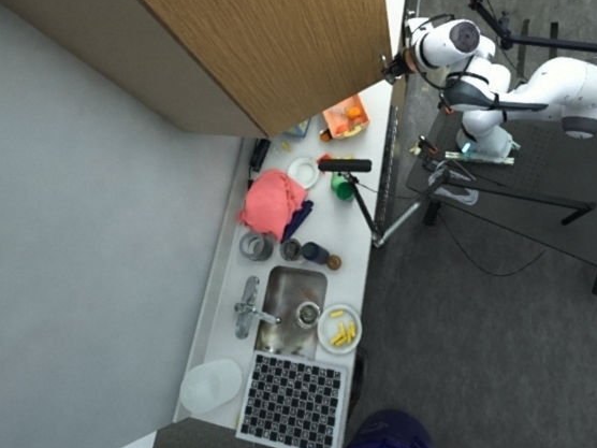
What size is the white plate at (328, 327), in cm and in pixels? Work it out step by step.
Physical size ≈ 17.6 cm
Endpoints: (318, 329), (361, 329)
Size in pixels = 361 - 318 = 43 px
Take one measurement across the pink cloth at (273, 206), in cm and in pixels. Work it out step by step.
Physical size ≈ 23.3 cm
Endpoints: (249, 190), (291, 218)
Size in pixels = √((291 - 249)² + (218 - 190)²) = 50 px
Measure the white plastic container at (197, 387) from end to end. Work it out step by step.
Physical size ≈ 24.1 cm
Endpoints: (180, 399), (240, 369)
Size in pixels = √((240 - 180)² + (399 - 369)²) = 67 px
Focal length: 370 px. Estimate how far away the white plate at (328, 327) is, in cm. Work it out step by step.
Depth = focal length × physical size / size in pixels = 370 × 17.6 / 43 = 151.4 cm
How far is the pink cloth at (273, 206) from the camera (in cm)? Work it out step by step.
Depth = focal length × physical size / size in pixels = 370 × 23.3 / 50 = 172.4 cm
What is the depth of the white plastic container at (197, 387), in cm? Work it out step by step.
Depth = focal length × physical size / size in pixels = 370 × 24.1 / 67 = 133.1 cm
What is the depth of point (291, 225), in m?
1.623
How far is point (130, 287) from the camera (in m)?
1.128
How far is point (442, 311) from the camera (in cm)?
220.7
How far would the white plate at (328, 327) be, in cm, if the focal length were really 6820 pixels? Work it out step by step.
Depth = focal length × physical size / size in pixels = 6820 × 17.6 / 43 = 2791.4 cm
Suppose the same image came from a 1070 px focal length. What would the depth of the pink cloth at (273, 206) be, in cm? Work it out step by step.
Depth = focal length × physical size / size in pixels = 1070 × 23.3 / 50 = 498.6 cm
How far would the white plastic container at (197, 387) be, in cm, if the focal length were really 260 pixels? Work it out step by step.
Depth = focal length × physical size / size in pixels = 260 × 24.1 / 67 = 93.5 cm
